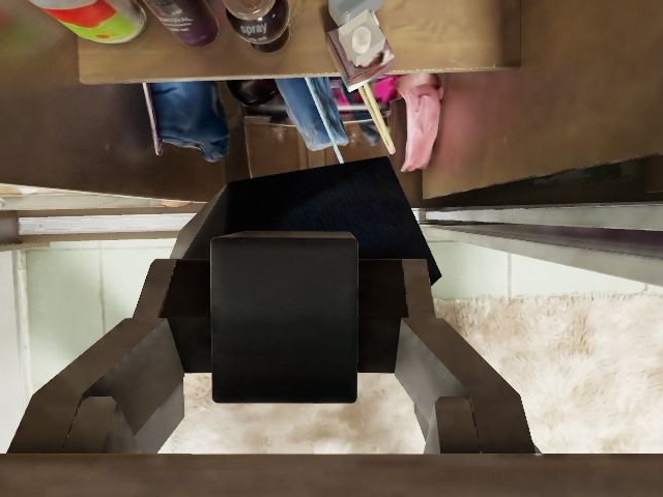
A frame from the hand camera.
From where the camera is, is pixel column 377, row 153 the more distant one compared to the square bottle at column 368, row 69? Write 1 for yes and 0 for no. 1
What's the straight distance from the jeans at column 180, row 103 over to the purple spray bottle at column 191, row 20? 32.5 cm
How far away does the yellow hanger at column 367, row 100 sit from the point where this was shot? 81.2 cm
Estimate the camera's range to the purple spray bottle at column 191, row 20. 55.8 cm
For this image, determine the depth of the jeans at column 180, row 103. 87.0 cm
